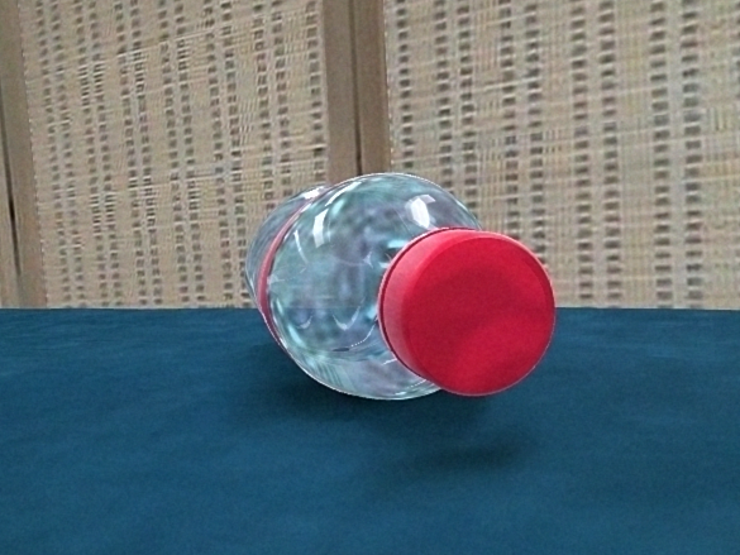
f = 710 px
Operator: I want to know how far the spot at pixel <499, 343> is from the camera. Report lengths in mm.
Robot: 132
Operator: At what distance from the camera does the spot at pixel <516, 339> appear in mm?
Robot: 133
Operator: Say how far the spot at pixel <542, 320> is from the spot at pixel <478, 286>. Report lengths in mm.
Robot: 14
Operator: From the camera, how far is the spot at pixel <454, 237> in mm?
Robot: 131
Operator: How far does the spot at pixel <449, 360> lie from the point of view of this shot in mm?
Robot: 130
